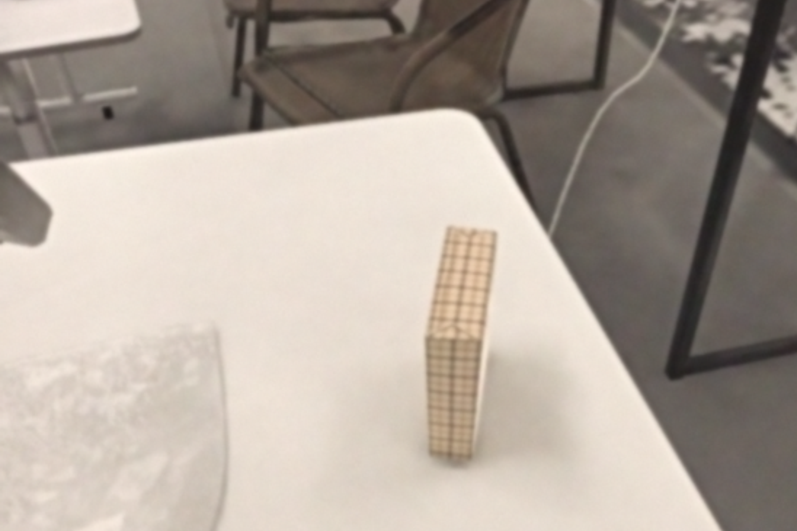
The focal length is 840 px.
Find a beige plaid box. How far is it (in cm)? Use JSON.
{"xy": [450, 344], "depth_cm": 44.3}
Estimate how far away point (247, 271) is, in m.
0.646
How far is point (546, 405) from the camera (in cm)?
54.6
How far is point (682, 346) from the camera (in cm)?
158.6
